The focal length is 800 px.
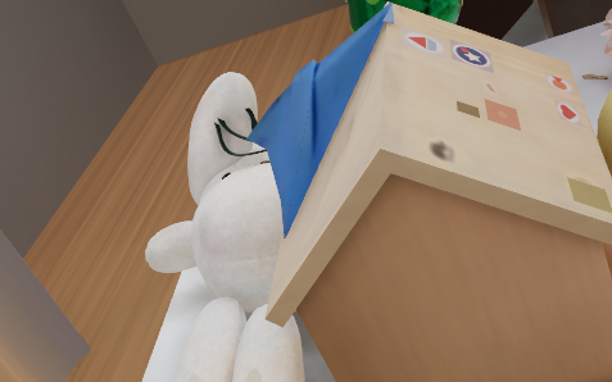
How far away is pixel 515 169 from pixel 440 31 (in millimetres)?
182

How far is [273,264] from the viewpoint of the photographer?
2.312ft

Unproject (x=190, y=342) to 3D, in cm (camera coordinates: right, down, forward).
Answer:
(-10.1, 13.3, 70.5)

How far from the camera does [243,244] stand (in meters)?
0.705

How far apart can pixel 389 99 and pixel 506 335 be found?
0.183m

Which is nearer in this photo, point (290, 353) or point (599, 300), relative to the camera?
point (599, 300)

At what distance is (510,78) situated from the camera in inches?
23.56

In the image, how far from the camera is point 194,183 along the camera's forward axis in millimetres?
877

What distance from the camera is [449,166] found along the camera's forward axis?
470mm

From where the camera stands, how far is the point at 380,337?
0.565m

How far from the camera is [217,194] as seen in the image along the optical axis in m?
0.740

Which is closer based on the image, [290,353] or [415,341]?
[415,341]

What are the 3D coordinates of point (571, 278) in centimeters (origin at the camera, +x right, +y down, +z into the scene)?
(17.2, 5.7, 51.8)

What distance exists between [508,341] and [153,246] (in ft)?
1.394

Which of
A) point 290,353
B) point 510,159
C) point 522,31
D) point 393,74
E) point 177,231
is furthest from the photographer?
point 522,31

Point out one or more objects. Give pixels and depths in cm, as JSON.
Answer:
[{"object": "blue folded sheet", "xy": [308, 114], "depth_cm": 60.6}]

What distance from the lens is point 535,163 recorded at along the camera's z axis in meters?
0.505

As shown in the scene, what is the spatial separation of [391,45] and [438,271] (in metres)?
0.169
